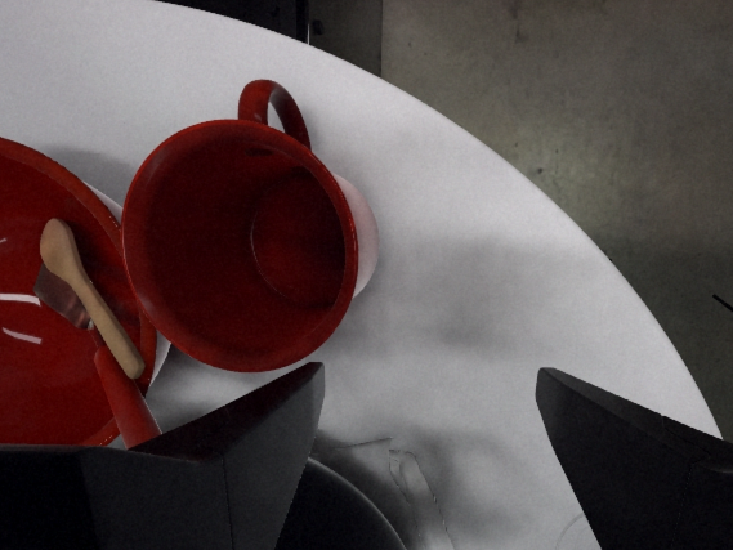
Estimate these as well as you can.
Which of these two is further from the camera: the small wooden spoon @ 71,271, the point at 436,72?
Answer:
point at 436,72
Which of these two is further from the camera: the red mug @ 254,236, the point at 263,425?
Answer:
red mug @ 254,236
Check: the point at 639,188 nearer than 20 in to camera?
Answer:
no
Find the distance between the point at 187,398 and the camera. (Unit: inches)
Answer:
9.8
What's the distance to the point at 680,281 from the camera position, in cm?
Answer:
77.9
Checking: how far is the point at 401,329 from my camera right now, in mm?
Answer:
214
